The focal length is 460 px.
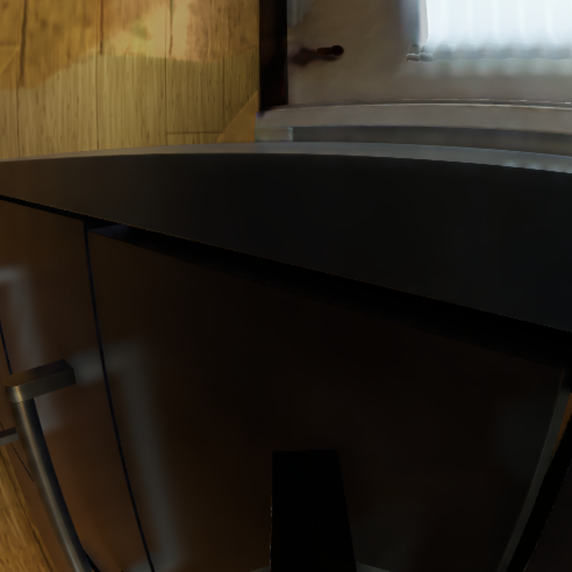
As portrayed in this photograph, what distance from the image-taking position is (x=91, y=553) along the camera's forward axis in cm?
32.9

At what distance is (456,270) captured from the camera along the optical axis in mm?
62

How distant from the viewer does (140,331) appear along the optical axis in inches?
5.58

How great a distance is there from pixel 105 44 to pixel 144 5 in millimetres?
109

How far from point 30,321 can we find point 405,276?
24.6 centimetres

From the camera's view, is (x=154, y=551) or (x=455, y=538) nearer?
(x=455, y=538)

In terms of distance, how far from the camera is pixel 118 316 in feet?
0.498

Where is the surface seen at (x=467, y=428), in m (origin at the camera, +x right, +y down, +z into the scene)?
(0.029, 0.023, 0.069)

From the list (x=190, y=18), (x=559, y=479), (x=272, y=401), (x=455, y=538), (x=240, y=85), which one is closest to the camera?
(x=455, y=538)

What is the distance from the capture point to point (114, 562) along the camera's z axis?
0.271 m

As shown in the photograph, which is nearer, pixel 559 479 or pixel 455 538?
pixel 455 538

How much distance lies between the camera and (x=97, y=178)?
0.442 feet

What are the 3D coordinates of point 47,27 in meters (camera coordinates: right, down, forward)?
(-0.368, -0.394, 0.570)

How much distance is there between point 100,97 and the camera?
671 millimetres

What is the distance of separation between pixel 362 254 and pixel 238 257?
1.92 inches

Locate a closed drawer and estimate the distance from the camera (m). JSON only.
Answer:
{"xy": [88, 459], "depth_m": 0.228}

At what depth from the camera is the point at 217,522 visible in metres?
0.139

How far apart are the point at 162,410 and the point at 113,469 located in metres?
0.083
